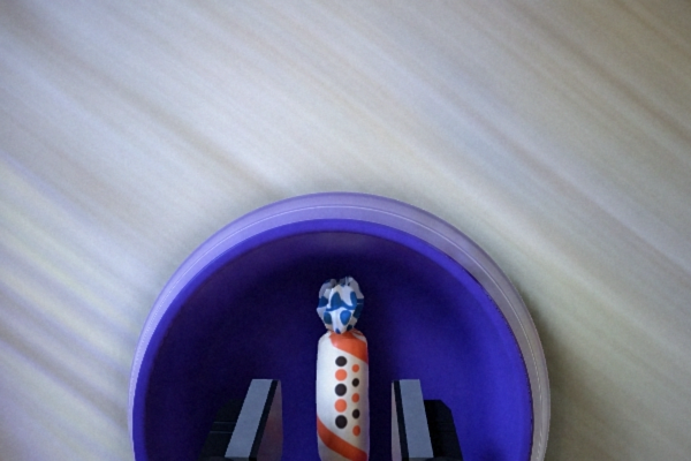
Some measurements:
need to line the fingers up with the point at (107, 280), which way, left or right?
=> Going by the photo, left.
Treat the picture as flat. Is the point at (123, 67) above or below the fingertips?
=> The point at (123, 67) appears above the fingertips in the picture.
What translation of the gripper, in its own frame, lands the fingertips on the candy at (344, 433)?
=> The move is 0.2 cm to the right, 0.8 cm down and 1.0 cm forward.
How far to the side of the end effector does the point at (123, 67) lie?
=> I'd say 6.7 cm to the left.
